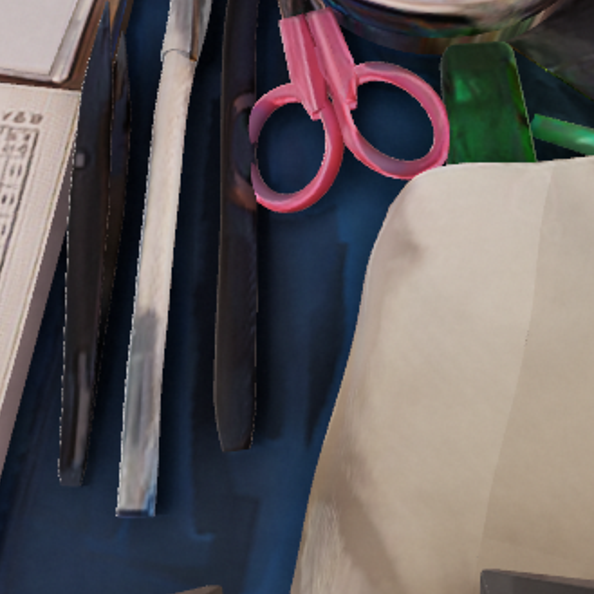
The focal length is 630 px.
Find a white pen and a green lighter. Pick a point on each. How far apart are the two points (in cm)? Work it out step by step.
White pen: at (167, 179), depth ≈ 15.4 cm
Green lighter: at (470, 87), depth ≈ 15.9 cm
Difference in the image plane ≈ 8.0 cm
Depth difference = 15.9 − 15.4 = 0.5 cm
Total distance = √(difference in the image plane² + depth difference²) = √(8.0² + 0.5²) = 8.0 cm
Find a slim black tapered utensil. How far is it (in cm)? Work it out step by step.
Location: (92, 174)
Edges: (71, 485), (111, 41)
Span in pixels = √((111 − 71)² + (485 − 41)²) = 446 px
Real span ≈ 10.8 cm
Depth = focal length × real span ÷ span in pixels = 630 × 10.8 ÷ 446 = 15.3 cm
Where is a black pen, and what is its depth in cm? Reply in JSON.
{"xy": [235, 289], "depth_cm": 14.8}
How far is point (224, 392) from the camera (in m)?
0.14
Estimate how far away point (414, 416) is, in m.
0.14
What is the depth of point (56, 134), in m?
0.16
